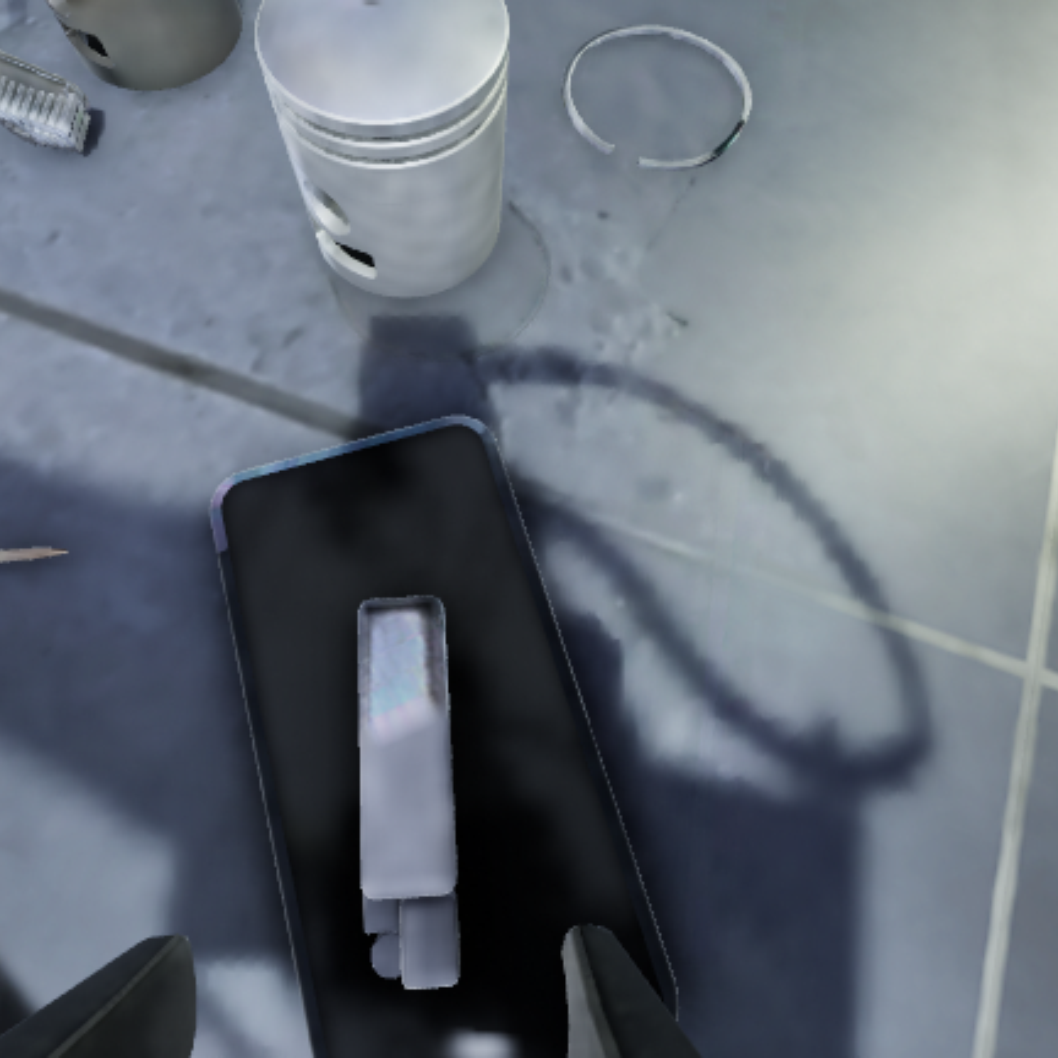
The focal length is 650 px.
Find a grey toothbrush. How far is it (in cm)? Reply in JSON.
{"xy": [64, 118], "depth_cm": 19.9}
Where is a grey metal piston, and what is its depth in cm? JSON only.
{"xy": [410, 118], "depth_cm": 14.0}
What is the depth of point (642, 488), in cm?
17.9
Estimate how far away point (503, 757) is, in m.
0.15
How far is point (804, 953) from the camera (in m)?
0.15
